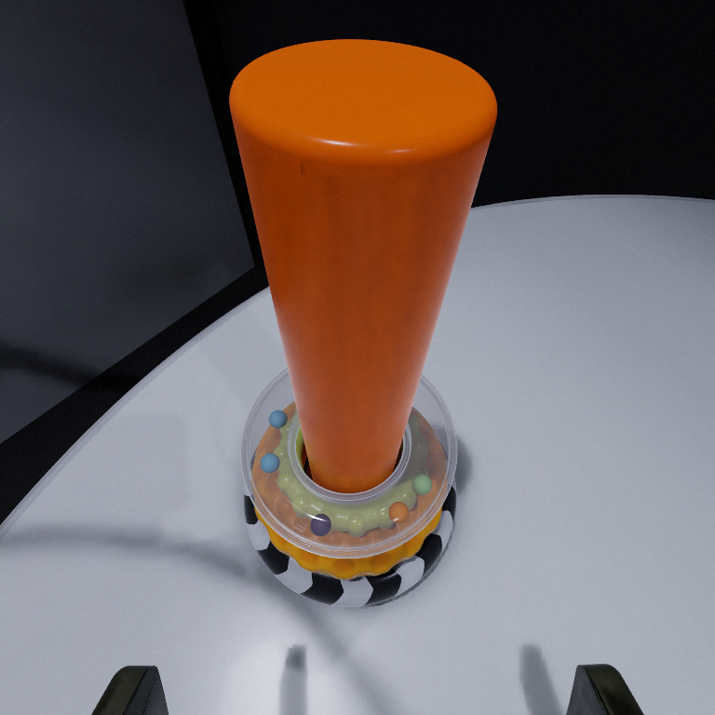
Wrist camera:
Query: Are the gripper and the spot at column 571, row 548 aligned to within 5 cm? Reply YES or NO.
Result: NO
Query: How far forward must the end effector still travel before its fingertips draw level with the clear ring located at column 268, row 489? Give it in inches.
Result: 1.7 in
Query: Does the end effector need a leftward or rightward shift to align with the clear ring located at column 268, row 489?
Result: Left
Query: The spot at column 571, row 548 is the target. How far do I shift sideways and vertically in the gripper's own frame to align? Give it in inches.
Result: Right: 4.0 in, then down: 2.2 in
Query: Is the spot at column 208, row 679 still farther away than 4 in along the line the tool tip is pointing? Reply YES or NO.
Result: NO
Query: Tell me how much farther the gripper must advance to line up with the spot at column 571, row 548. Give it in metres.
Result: 0.086 m
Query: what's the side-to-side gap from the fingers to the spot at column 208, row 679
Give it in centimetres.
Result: Left: 6.7 cm
